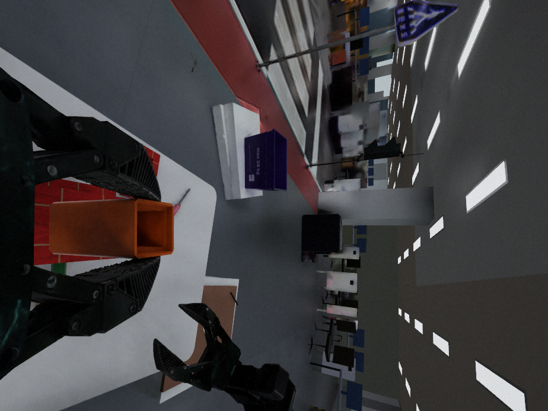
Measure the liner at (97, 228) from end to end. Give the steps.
Physical size ≈ 9.5 cm
Endpoints: (49, 228), (173, 228)
Apparent size = 173 - 49 = 124 px
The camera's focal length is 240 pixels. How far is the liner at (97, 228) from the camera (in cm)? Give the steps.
Depth = focal length · physical size / apparent size = 240 · 9.5 / 124 = 18.4 cm
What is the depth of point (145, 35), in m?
1.55
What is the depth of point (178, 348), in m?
0.75
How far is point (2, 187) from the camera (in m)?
0.06
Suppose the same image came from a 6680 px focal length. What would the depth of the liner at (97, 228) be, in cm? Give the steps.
Depth = focal length · physical size / apparent size = 6680 · 9.5 / 124 = 511.8 cm
